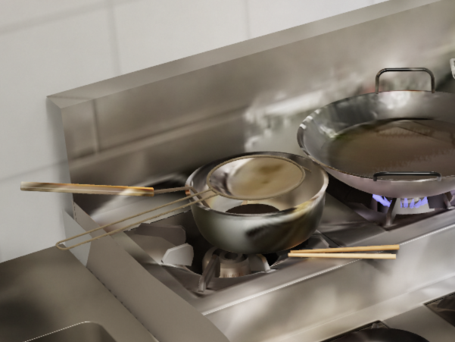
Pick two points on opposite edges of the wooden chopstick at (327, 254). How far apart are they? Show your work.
Real span ~ 19.3 cm
Opposite edges: (288, 254), (395, 256)
Apparent span = sqrt((395 - 288)**2 + (256 - 254)**2) = 107 px
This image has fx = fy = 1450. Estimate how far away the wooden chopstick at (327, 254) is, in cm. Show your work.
Distance from the camera = focal length * real span / apparent span = 1450 * 19.3 / 107 = 261.5 cm
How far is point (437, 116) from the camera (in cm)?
295.8
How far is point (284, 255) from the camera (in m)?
2.687
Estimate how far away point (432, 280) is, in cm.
270.2
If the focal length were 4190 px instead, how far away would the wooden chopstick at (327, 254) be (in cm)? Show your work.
Distance from the camera = focal length * real span / apparent span = 4190 * 19.3 / 107 = 755.8 cm
